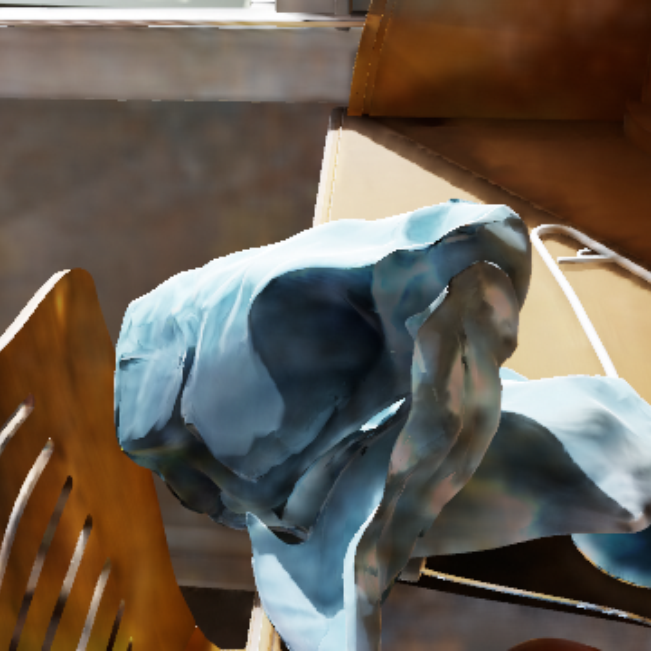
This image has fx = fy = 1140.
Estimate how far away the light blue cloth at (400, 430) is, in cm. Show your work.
Actual size ≈ 18.5 cm
Endpoints: (309, 229), (457, 553)
Size in pixels = √((457 − 309)² + (553 − 229)²) = 356 px
Distance from the camera = focal length × actual size / size in pixels = 1140 × 18.5 / 356 = 59.2 cm
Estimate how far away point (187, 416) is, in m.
0.606
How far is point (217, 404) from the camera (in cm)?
59.1
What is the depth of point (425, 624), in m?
0.573
